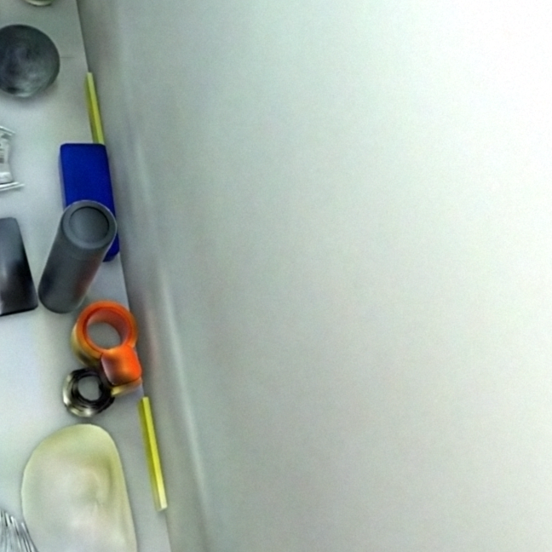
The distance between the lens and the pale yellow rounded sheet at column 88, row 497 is one thousand ninety-seven millimetres.
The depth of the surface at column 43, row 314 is one thousand two hundred fifteen millimetres.
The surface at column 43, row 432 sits one thousand one hundred fifty-seven millimetres from the camera.
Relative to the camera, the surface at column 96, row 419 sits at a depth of one thousand one hundred eighty-nine millimetres.
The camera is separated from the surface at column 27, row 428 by one thousand one hundred fifty-one millimetres.
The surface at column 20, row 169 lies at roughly one thousand two hundred eighty-three millimetres from the camera.
